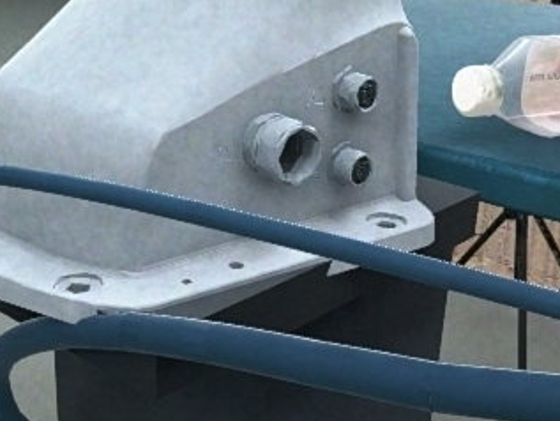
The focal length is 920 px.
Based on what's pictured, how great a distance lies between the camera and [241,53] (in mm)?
329

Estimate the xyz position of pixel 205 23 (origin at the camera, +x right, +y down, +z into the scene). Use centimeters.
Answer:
(-2.7, -6.6, 33.0)

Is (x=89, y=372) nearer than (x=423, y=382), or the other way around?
(x=423, y=382)

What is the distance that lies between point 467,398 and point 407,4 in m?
0.98

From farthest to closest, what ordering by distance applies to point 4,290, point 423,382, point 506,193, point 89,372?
point 506,193 → point 89,372 → point 4,290 → point 423,382

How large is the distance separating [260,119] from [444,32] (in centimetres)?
67.3

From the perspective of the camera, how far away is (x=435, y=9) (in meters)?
1.12

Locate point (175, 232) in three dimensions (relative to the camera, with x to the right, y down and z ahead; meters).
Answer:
(-0.037, 0.008, 0.325)

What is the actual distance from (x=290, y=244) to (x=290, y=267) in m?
0.09

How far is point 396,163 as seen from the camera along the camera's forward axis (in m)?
0.39

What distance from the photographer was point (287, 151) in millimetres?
344

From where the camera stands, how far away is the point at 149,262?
321mm

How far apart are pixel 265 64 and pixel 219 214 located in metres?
0.10

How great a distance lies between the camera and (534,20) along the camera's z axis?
1.07 m

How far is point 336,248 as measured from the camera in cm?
23.7

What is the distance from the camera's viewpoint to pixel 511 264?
6.768ft

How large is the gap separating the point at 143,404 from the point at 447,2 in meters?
0.88

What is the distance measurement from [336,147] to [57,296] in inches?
4.98

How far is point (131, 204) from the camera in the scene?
26.1 centimetres

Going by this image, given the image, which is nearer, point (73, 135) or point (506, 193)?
point (73, 135)

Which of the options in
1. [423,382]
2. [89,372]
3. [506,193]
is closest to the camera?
[423,382]

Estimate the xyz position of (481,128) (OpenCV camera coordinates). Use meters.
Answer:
(0.132, -0.054, 0.615)

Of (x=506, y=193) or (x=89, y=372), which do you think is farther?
(x=506, y=193)
